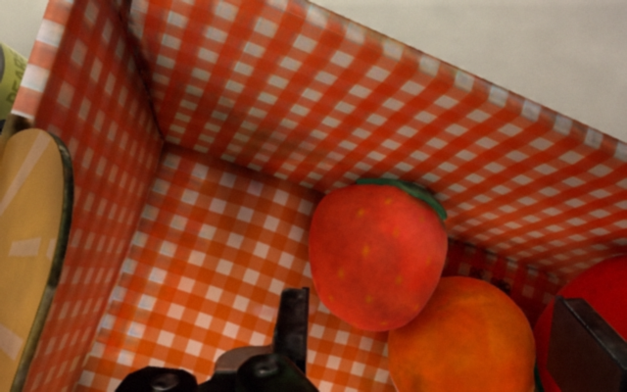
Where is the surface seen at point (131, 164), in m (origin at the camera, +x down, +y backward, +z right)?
(-0.010, -0.197, -0.058)

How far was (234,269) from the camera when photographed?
0.233 m

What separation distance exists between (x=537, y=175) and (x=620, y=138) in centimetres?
13.4

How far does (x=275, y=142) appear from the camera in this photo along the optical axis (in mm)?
212

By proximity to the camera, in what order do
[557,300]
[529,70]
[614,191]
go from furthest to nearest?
[529,70], [614,191], [557,300]

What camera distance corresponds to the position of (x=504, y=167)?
19.3cm

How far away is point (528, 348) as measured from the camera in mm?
214

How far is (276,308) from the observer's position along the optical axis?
0.774 ft

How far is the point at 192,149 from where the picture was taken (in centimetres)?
23.1

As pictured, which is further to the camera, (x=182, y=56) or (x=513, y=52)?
(x=513, y=52)

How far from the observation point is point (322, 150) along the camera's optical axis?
0.210 meters

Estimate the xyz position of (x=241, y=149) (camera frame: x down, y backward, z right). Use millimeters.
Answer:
(-17, -223, -26)

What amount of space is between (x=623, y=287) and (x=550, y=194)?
0.039m

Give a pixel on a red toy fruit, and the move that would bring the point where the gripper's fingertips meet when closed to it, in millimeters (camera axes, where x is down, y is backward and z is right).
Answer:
(359, 246), offset (-17, -29, -16)

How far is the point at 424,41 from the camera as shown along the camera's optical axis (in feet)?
1.053

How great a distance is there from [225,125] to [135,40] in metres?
0.047

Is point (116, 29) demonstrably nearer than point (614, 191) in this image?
Yes

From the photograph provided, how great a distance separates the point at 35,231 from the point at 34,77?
0.043 meters
